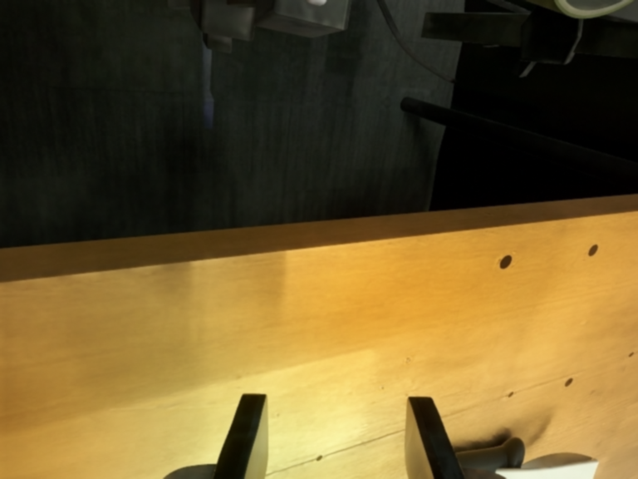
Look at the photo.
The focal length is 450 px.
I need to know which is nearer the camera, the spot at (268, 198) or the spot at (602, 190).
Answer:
spot at (602, 190)
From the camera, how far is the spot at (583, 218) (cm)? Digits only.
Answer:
28.1
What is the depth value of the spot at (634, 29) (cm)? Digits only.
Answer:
25.7
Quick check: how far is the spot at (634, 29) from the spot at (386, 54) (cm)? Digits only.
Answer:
92.6
